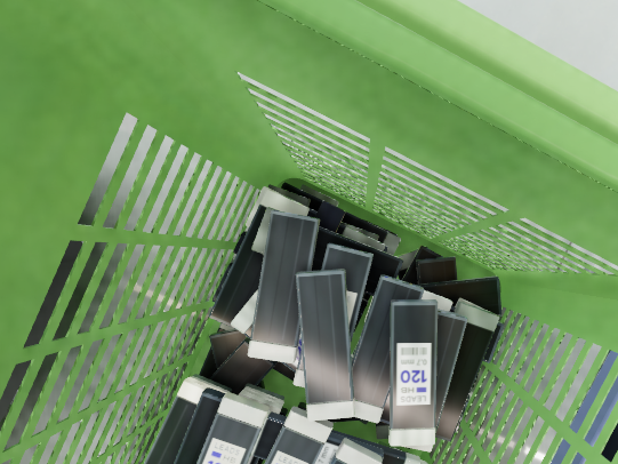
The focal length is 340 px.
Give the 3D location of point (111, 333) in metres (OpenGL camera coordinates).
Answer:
(-0.095, -0.055, -0.211)

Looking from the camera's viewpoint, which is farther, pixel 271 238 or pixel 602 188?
pixel 271 238

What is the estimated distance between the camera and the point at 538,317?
0.670 ft

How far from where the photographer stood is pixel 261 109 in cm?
17.9

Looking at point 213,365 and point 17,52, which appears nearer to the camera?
point 17,52

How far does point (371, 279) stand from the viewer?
0.235 m

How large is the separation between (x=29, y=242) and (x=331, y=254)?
0.140 metres

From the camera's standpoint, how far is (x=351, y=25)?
88mm

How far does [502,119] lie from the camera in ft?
0.262

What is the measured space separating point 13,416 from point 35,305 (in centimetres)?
5.6

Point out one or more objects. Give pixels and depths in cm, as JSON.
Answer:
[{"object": "green basket", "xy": [55, 36], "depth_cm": 12.9}, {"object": "grey lead case", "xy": [273, 317], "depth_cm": 24.2}]

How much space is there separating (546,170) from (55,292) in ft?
1.012

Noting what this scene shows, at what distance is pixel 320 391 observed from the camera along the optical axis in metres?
0.228

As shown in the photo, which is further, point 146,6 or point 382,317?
point 382,317

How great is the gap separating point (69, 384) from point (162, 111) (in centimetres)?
14.1

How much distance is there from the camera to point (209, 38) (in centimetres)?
13.5

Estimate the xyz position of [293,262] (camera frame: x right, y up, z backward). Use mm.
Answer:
(-3, -22, -238)

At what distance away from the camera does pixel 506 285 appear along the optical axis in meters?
0.254
